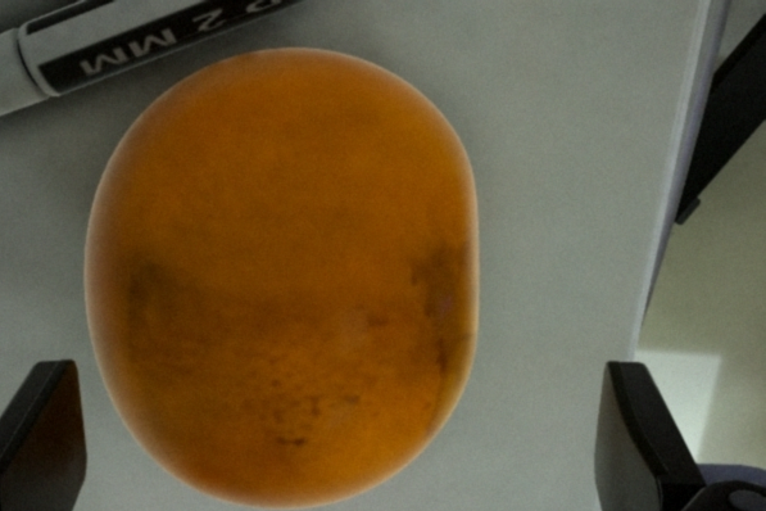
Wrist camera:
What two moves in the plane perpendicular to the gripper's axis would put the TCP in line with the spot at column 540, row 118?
4.6 centimeters to the right / 3.1 centimeters up

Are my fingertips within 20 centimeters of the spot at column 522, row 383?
Yes

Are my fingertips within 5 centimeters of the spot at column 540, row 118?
No

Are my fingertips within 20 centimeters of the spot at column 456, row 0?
Yes

